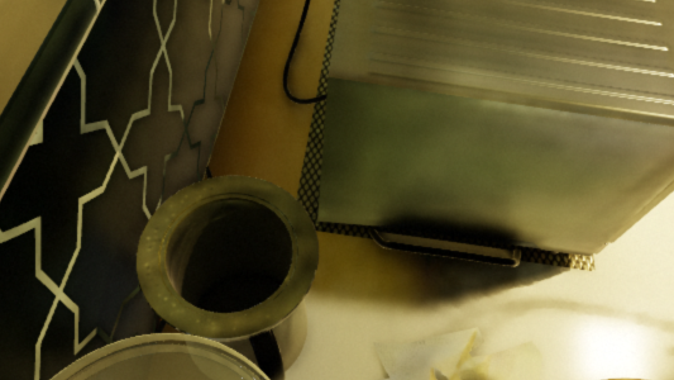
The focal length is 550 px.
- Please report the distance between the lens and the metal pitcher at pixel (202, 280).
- 531 millimeters
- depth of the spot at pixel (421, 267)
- 597 millimeters
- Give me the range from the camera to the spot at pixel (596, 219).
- 520 millimeters
